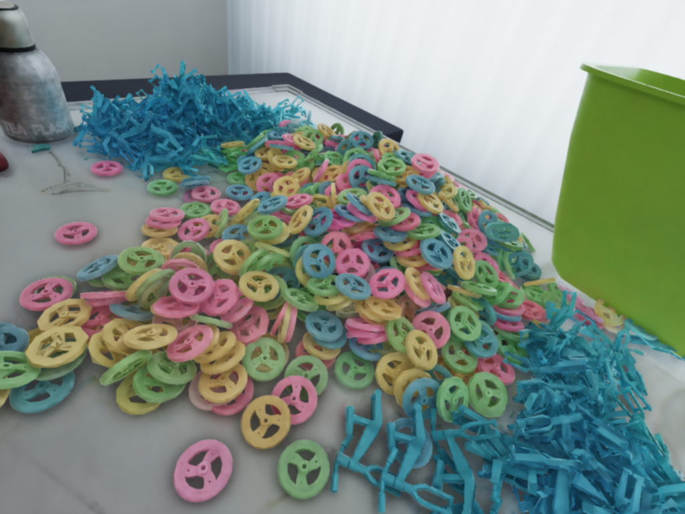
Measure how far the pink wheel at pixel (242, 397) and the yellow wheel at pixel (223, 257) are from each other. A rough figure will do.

The vector from the pink wheel at pixel (242, 397) to the yellow wheel at pixel (223, 257) has a length of 11 cm.

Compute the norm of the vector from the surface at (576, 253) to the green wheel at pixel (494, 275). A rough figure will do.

The real-world distance between the surface at (576, 253) and the green wheel at pixel (494, 275) is approximately 10 cm.

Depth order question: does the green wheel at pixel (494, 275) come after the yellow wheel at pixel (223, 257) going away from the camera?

Yes.

